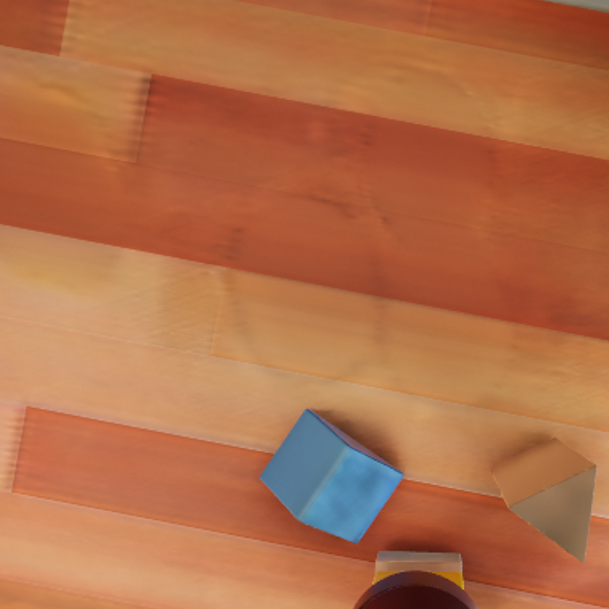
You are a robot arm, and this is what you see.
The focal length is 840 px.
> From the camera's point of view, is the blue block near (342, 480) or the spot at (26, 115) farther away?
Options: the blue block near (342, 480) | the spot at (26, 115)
the spot at (26, 115)
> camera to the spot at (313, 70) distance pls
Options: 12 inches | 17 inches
12 inches
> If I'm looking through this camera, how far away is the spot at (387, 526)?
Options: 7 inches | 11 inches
11 inches
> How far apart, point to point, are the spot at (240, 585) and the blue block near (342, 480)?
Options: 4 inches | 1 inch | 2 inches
2 inches
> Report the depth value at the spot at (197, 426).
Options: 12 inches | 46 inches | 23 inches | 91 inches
12 inches
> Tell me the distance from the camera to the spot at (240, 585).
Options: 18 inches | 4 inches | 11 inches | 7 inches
11 inches
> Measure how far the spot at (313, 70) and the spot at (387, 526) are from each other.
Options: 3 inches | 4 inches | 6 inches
6 inches
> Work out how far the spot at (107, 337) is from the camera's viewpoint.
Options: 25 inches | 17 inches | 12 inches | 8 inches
12 inches
